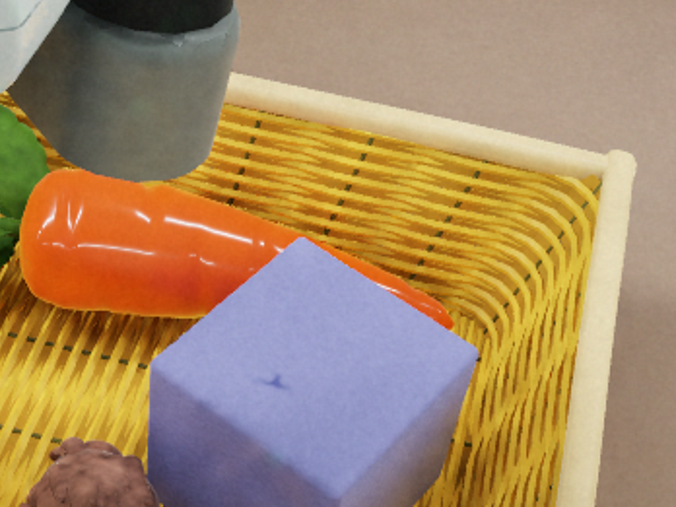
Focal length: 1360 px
the depth at point (292,269)? Reply in plain English. 14.3 inches.
the depth at the brown toy animal at (78,504)? Reply in plain English. 13.0 inches.
the depth at the purple block at (375,399)? Reply in plain English. 13.2 inches.
the depth at point (148,146)? Reply in plain English. 8.0 inches.
the depth at point (540,61)? Reply in plain English. 21.6 inches.
the depth at point (591,125)? Reply in plain English. 20.7 inches.
how far between point (292,269) and the purple block at (375,399)
Reply in plain English. About 1.9 inches apart.
